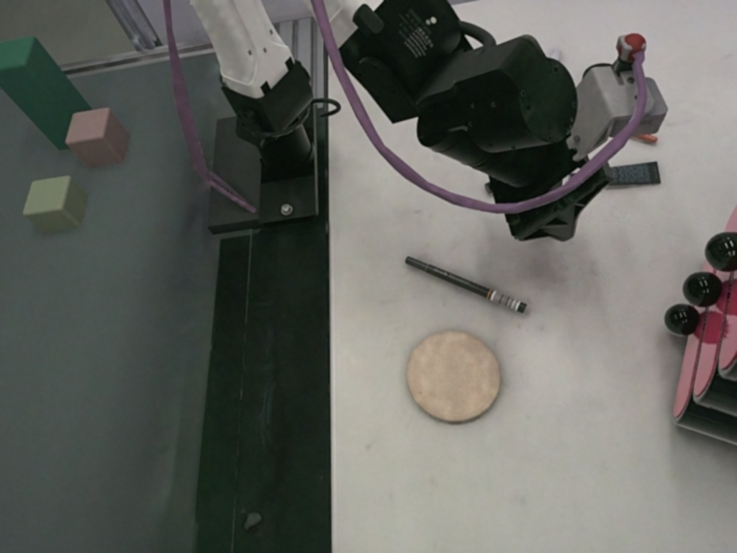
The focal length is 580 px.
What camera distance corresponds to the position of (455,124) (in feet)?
1.436

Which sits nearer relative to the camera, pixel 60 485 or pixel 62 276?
pixel 60 485

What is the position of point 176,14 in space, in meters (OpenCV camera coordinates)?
(-0.296, -0.404, 0.903)

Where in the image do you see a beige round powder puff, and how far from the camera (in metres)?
(467, 383), 0.576 metres

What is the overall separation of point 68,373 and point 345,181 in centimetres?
39.7

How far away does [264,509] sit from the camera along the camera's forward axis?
1.838 ft

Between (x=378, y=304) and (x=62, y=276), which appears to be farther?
(x=62, y=276)

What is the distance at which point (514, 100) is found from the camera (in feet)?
1.272

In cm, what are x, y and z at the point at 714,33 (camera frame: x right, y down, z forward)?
(44.8, -31.4, 75.7)

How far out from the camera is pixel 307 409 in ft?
1.975

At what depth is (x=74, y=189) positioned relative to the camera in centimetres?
77.5

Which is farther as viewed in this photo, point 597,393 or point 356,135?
point 356,135

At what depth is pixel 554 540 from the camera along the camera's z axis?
50.7cm

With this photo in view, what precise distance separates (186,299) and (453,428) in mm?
344

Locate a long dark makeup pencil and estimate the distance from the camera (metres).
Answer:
(444,275), 0.640 metres

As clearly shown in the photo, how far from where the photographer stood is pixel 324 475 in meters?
0.566

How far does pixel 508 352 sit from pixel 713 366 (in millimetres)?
195

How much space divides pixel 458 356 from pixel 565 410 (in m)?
0.112

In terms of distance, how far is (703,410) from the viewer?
1.590ft

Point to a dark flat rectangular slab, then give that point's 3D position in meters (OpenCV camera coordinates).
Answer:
(639, 173), at (0.306, -0.116, 0.660)
